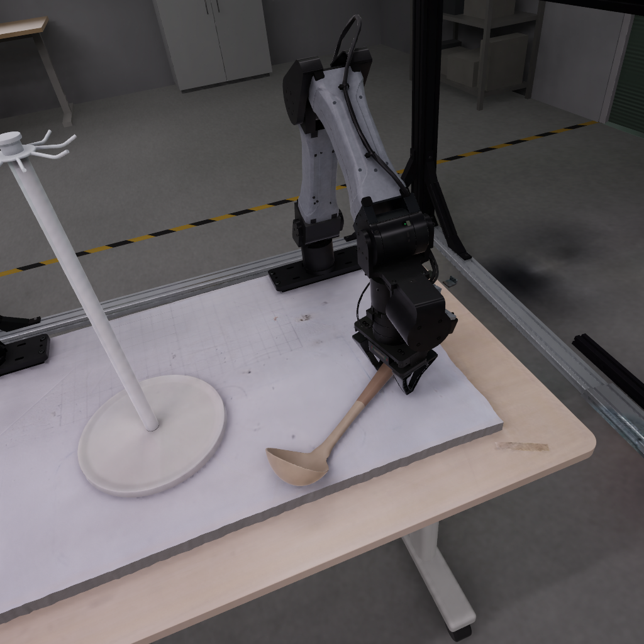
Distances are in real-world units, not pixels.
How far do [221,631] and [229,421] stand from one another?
0.66 metres

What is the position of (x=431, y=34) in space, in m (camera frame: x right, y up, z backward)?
(0.395, 1.043, -1.826)

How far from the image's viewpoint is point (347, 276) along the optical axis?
99.5 centimetres

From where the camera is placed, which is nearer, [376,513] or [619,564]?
[376,513]

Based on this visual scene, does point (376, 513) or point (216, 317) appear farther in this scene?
point (216, 317)

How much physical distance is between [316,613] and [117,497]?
67.5 centimetres

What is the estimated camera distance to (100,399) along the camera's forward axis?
2.624ft

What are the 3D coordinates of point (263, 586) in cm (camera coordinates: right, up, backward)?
(-6.6, -30.0, -57.2)

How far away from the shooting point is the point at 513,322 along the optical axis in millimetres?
1789

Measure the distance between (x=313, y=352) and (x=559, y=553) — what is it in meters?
0.81

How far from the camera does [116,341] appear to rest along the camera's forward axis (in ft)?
2.05

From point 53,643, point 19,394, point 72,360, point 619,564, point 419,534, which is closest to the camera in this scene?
point 53,643

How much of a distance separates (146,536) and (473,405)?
46.2 centimetres

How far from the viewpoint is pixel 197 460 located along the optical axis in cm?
67.5

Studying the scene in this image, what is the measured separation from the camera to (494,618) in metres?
1.08

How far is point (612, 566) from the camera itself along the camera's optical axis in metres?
1.13

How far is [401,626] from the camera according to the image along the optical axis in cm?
108.3
